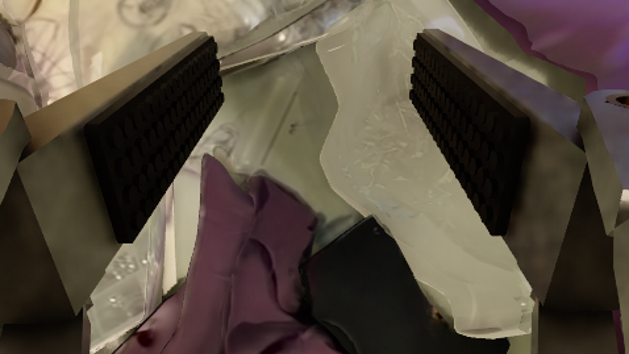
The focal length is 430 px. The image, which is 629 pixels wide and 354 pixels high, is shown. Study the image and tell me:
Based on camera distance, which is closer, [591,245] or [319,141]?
[591,245]

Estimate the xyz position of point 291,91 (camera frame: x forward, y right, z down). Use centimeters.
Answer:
(27.0, -1.4, -5.3)

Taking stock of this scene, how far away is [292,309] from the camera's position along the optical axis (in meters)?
0.24

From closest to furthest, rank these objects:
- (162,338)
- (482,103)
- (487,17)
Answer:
1. (482,103)
2. (162,338)
3. (487,17)

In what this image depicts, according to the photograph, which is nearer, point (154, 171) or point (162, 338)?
point (154, 171)

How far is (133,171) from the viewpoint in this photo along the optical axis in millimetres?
71

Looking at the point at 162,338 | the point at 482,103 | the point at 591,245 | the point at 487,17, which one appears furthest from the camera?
the point at 487,17

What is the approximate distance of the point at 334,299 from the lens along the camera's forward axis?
0.781ft

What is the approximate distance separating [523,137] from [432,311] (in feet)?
0.64

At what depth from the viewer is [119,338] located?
0.28 metres

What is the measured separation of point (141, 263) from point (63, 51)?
0.13m

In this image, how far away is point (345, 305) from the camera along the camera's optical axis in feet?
0.78

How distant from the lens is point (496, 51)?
0.25 metres

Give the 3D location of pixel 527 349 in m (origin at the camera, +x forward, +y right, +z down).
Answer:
(0.241, 0.122, 0.099)

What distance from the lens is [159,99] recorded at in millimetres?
80

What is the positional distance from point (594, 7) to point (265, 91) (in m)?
0.18

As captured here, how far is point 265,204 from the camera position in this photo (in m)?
0.26

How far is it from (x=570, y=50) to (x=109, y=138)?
20.7 cm

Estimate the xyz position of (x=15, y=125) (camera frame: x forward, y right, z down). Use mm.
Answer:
(48, -32, -6)

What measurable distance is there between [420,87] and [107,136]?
0.261ft

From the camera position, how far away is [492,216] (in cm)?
6.8

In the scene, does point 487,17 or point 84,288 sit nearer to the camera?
point 84,288

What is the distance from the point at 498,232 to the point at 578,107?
0.02 meters
